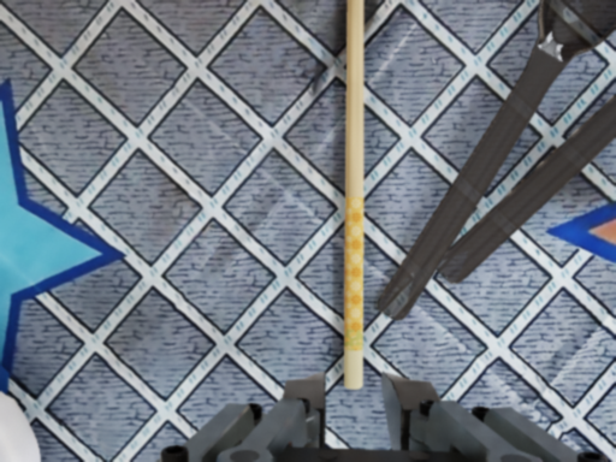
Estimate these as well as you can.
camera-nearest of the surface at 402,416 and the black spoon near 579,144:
The surface at 402,416
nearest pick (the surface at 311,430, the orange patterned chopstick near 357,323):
The surface at 311,430
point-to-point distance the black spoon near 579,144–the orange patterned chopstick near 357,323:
11.6 cm
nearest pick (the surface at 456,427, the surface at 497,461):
The surface at 497,461
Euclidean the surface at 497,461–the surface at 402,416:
5.4 cm
